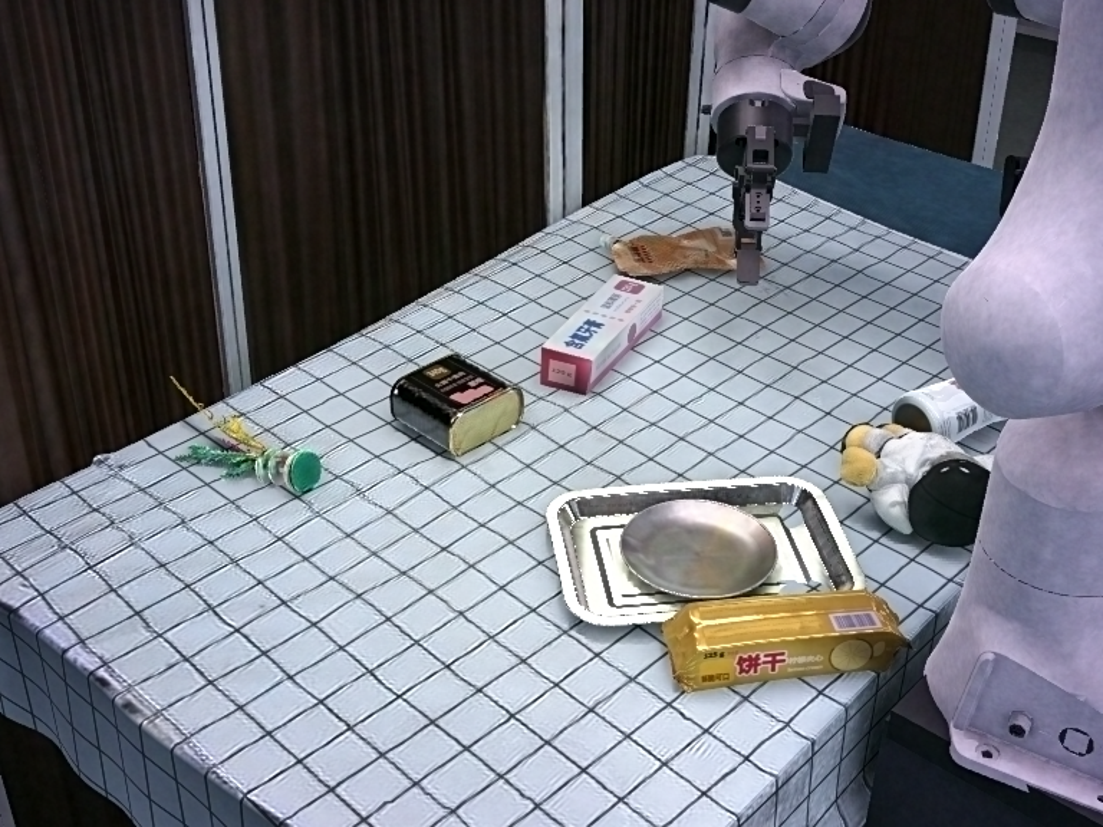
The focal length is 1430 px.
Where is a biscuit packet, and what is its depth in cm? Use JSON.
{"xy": [734, 641], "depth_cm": 106.8}
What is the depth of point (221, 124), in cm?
144.8
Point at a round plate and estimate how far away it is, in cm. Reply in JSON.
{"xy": [740, 544], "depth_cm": 122.6}
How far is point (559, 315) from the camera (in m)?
1.569
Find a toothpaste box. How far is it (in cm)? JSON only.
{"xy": [621, 323], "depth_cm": 147.3}
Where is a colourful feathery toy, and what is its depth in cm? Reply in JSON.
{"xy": [280, 468], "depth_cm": 129.3}
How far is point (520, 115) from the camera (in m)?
1.712
